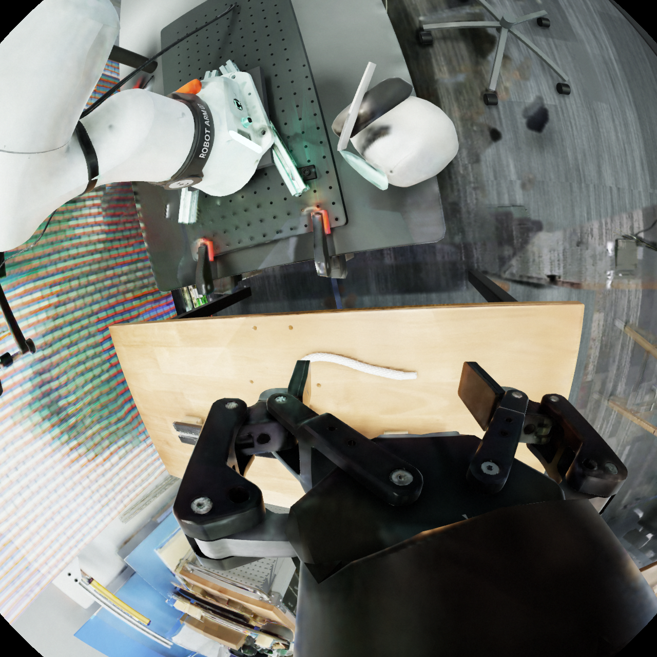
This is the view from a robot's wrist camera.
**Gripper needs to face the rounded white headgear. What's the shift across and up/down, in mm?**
43 millimeters right / 185 millimeters up

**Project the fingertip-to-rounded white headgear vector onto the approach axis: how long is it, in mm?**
149 millimeters

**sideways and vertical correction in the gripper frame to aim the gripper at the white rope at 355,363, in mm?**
13 millimeters right / 159 millimeters down

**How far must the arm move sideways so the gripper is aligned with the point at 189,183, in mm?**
221 millimeters left

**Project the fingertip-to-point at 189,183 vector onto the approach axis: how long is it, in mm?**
228 millimeters

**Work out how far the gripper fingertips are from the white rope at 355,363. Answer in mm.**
382 millimeters

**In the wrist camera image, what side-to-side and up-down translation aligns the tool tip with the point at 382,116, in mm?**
23 millimeters right / 207 millimeters up

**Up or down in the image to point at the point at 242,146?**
Up

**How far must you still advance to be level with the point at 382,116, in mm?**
168 millimeters

